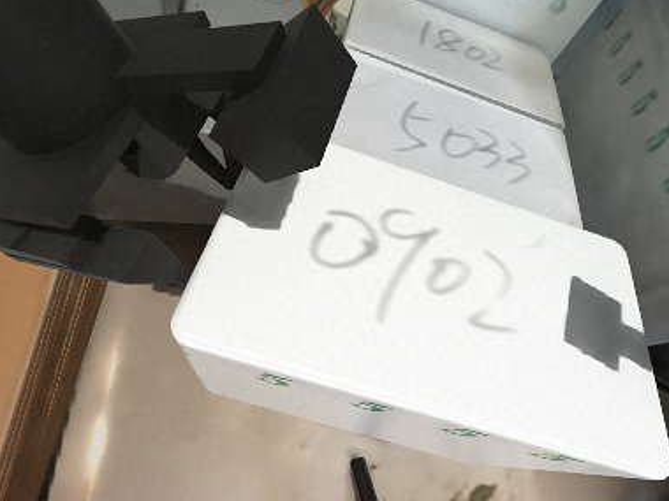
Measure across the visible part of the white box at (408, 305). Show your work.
Real size ≈ 25.0 cm
Edge pixels: (204, 249), (652, 372)
Size in pixels = √((652 - 204)² + (372 - 249)²) = 465 px
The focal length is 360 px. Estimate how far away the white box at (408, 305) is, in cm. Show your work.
Distance = focal length × real size / size in pixels = 360 × 25.0 / 465 = 19.4 cm
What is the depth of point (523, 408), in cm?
17.5
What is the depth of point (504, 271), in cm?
21.1
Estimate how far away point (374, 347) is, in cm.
17.2
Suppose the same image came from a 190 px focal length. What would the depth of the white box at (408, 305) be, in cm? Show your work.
Distance = focal length × real size / size in pixels = 190 × 25.0 / 465 = 10.2 cm
